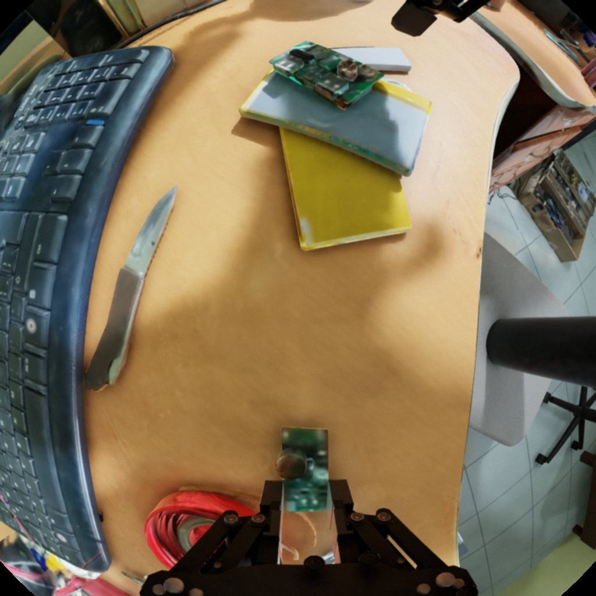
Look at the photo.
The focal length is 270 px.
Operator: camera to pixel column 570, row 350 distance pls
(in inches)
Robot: about 11.8 in
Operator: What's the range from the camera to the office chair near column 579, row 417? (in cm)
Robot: about 68.2 cm
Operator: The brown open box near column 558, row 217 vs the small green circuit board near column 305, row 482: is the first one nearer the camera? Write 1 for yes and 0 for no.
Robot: 0
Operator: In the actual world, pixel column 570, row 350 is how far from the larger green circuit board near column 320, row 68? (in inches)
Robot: about 21.2 in
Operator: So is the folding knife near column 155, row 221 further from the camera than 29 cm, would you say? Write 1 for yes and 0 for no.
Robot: 0
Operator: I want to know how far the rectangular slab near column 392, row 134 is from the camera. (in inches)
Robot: about 4.7 in
